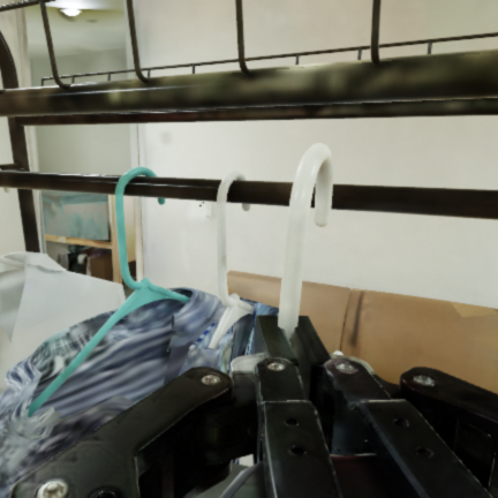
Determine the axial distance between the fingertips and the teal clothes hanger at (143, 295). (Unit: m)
0.222 meters from the fingertips.

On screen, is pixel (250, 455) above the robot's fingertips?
No.

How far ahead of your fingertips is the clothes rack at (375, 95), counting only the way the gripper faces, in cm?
Approx. 3.3 centimeters.

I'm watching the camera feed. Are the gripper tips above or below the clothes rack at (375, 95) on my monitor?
The gripper tips appear below the clothes rack at (375, 95) in the image.

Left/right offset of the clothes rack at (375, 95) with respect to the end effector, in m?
Estimate: 0.039 meters right.

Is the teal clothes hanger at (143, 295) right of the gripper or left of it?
The teal clothes hanger at (143, 295)? left.

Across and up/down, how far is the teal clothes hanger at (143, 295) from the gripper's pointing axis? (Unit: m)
You'd move 0.079 meters left and 0.063 meters down.

